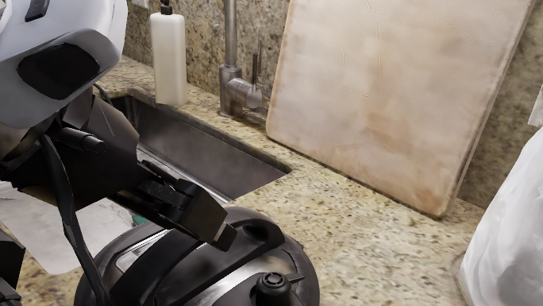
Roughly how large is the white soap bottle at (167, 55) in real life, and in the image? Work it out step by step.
True span ≈ 17.8 cm
Endpoints: (166, 15), (170, 104)
Span in pixels = √((170 − 166)² + (104 − 15)²) = 89 px
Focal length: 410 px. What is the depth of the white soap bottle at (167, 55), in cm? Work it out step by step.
Distance = focal length × true span / span in pixels = 410 × 17.8 / 89 = 82.0 cm
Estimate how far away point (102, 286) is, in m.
0.176
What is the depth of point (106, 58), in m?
0.184
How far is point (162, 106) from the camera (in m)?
0.884
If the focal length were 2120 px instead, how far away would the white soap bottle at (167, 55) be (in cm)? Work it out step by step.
Distance = focal length × true span / span in pixels = 2120 × 17.8 / 89 = 424.0 cm
